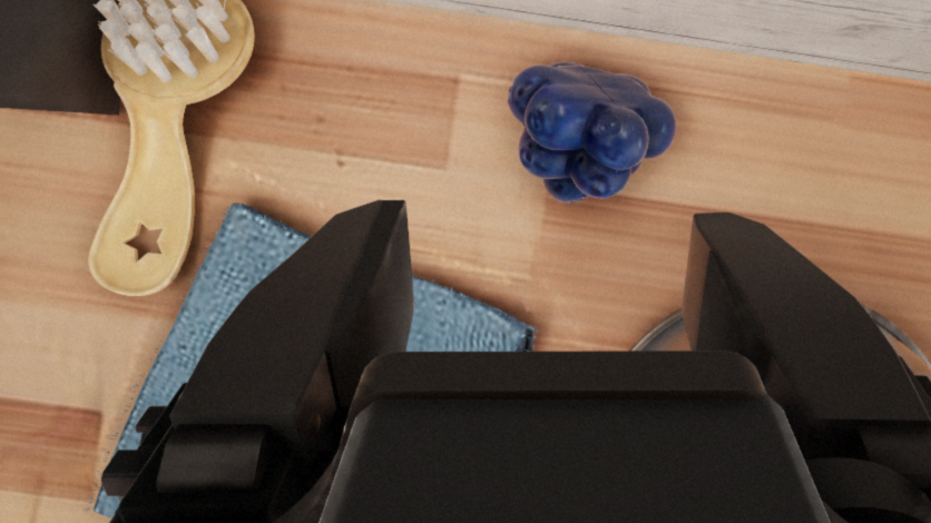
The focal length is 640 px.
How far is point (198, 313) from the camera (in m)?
0.192
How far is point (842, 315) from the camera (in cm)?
8.0
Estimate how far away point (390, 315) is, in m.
0.096
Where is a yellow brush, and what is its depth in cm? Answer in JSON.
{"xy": [205, 52], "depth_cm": 17.7}
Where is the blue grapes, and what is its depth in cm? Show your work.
Pixel: (596, 142)
Edge pixels: (529, 66), (632, 174)
Size in pixels = sqrt((632 - 529)^2 + (174 - 66)^2) = 149 px
Actual size ≈ 4.0 cm
Distance from the camera = focal length * actual size / size in pixels = 640 * 4.0 / 149 = 17.2 cm
